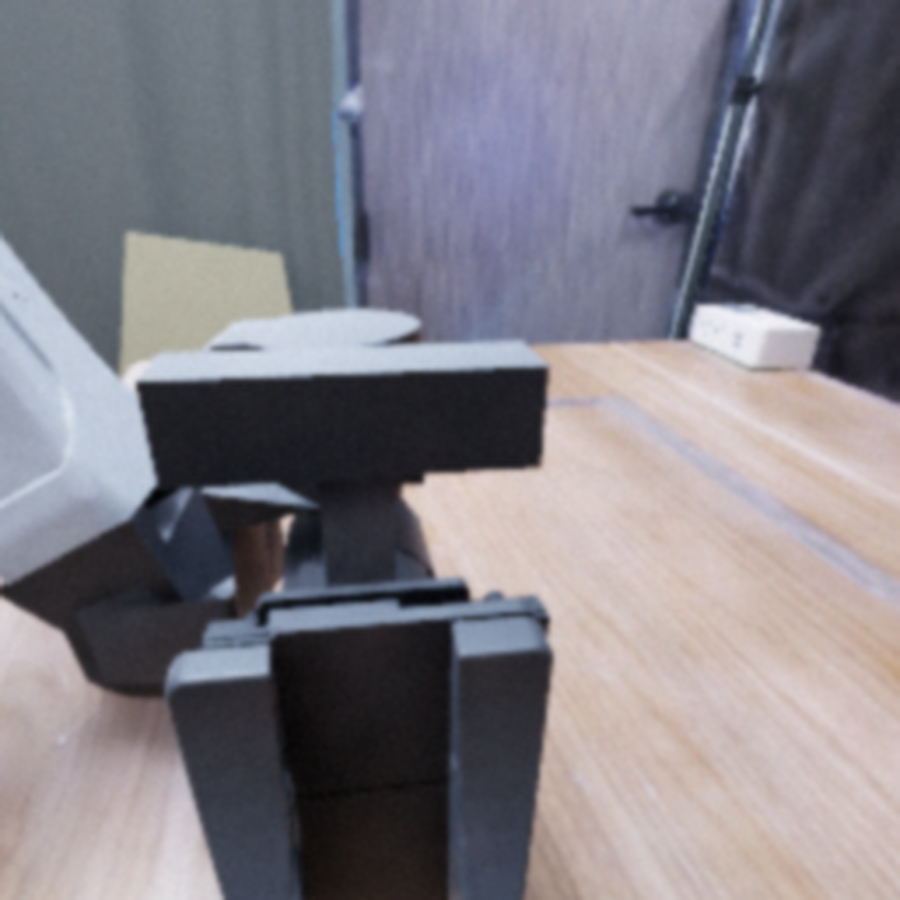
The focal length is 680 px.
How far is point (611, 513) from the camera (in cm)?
43.9
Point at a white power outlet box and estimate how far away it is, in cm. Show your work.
Pixel: (779, 344)
Endpoints: (693, 321), (812, 356)
Apparent size = √((812 - 693)² + (356 - 321)²) = 124 px
True size ≈ 14.5 cm
Distance from the camera = focal length × true size / apparent size = 680 × 14.5 / 124 = 79.5 cm
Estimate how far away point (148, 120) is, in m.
1.558
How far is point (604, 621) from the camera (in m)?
0.335
